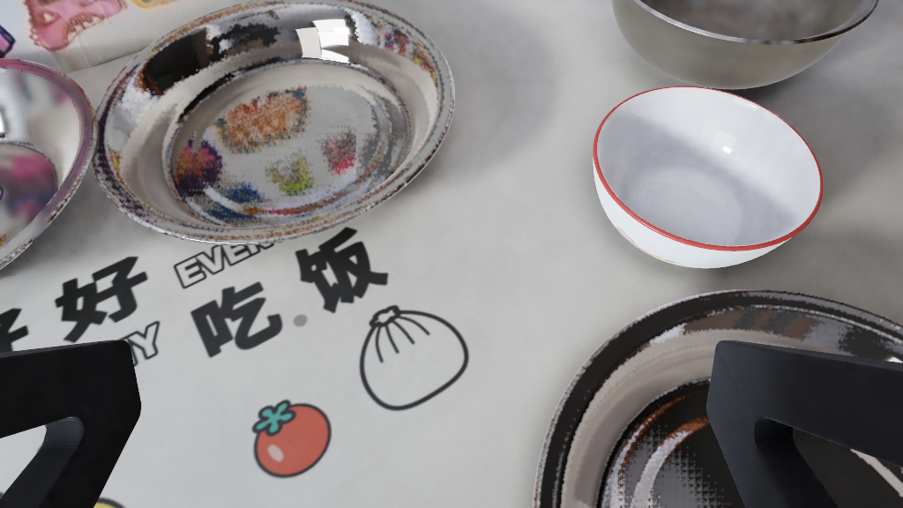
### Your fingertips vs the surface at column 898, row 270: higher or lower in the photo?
lower

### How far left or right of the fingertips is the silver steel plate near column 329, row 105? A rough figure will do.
6 cm to the left

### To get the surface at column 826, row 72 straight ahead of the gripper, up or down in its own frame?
up

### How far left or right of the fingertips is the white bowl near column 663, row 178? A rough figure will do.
10 cm to the right

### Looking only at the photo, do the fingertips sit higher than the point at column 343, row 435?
yes

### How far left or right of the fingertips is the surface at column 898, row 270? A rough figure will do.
19 cm to the right

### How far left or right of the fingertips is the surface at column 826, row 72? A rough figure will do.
20 cm to the right

